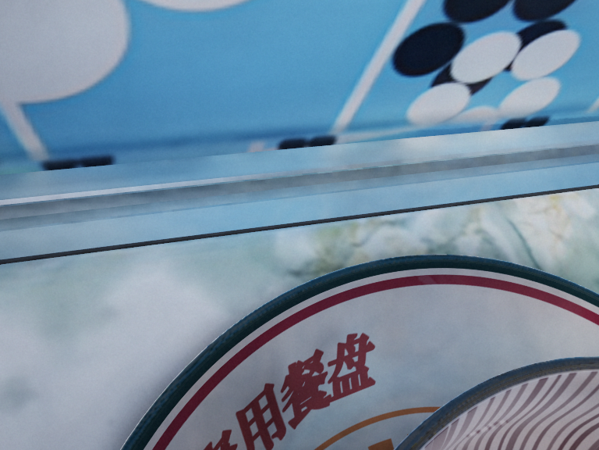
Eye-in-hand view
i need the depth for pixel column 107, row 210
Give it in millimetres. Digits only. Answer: 206
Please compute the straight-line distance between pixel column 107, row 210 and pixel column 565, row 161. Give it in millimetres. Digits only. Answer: 189
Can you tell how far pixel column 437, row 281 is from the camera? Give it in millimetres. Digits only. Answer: 167
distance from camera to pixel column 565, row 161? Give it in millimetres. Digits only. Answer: 264
